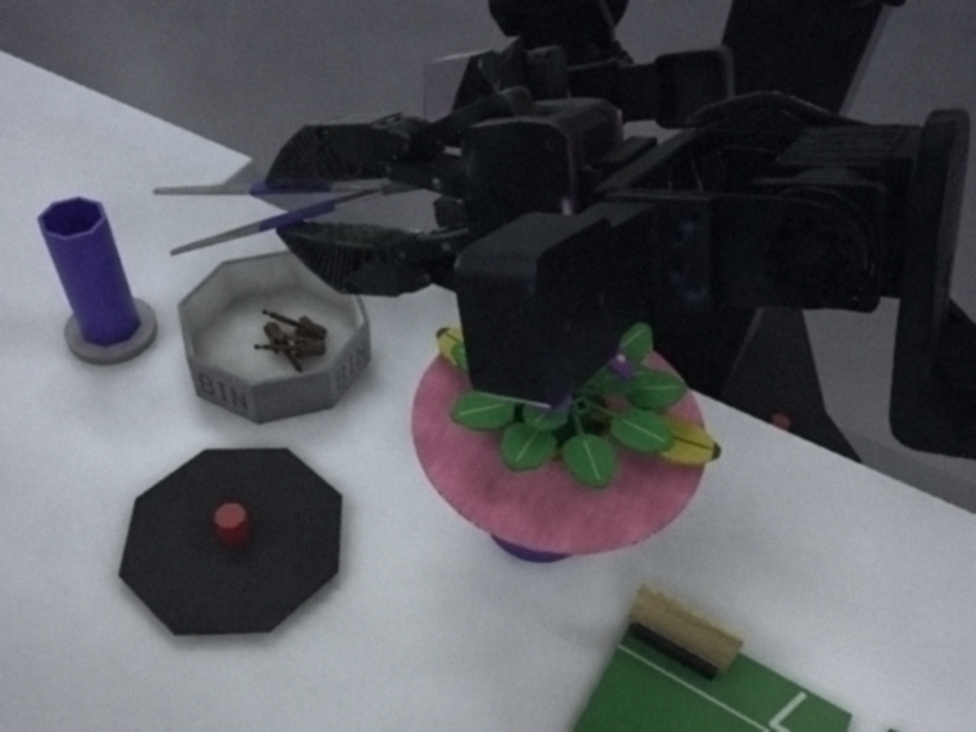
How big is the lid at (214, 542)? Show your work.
Physical span ≈ 15.1 cm
Opposite edges: (125, 542), (340, 542)
Span in pixels = 340 - 125 = 215 px
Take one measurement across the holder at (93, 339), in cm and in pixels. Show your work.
Physical span ≈ 14.0 cm
Opposite edges: (79, 196), (118, 363)
Span in pixels = √((118 - 79)² + (363 - 196)²) = 171 px
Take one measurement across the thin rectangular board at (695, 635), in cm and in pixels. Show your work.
Physical span ≈ 7.2 cm
Opposite edges: (634, 600), (734, 657)
Span in pixels = √((734 - 634)² + (657 - 600)²) = 115 px
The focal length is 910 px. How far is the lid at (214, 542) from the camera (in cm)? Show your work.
Depth = focal length · physical span / span in pixels = 910 · 15.1 / 215 = 63.9 cm
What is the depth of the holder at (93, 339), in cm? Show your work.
Depth = focal length · physical span / span in pixels = 910 · 14.0 / 171 = 74.5 cm
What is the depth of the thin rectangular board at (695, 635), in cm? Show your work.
Depth = focal length · physical span / span in pixels = 910 · 7.2 / 115 = 57.0 cm
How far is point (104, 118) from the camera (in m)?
1.55
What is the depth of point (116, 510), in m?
0.67
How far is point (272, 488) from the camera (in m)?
0.68
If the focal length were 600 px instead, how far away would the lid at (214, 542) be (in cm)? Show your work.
Depth = focal length · physical span / span in pixels = 600 · 15.1 / 215 = 42.1 cm
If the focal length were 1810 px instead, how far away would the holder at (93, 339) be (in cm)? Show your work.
Depth = focal length · physical span / span in pixels = 1810 · 14.0 / 171 = 148.2 cm
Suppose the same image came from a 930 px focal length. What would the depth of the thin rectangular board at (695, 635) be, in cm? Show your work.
Depth = focal length · physical span / span in pixels = 930 · 7.2 / 115 = 58.2 cm
